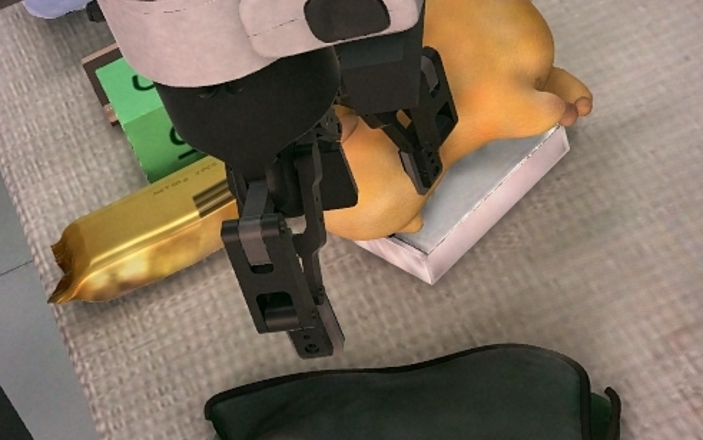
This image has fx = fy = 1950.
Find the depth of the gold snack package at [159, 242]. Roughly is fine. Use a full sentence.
The depth at the gold snack package at [159, 242] is 4 ft.
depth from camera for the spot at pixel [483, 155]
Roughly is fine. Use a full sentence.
In this image, the depth of the spot at pixel [483, 155] is roughly 4 ft.
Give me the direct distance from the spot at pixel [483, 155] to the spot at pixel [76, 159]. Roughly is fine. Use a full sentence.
Measured point to point, the spot at pixel [483, 155] and the spot at pixel [76, 159] are 1 ft apart.
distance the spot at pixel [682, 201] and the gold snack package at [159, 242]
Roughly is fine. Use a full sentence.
distance from the spot at pixel [682, 201] to the gold snack package at [159, 242] is roughly 1 ft
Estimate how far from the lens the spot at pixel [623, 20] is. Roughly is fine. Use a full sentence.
The distance between the lens and the spot at pixel [623, 20] is 4 ft.
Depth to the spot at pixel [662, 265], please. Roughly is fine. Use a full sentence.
From the viewpoint of this photo, the spot at pixel [662, 265] is 4 ft away.
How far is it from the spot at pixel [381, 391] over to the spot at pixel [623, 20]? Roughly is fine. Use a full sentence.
Measured point to point, the spot at pixel [381, 391] and the spot at pixel [623, 20] are 1 ft apart.
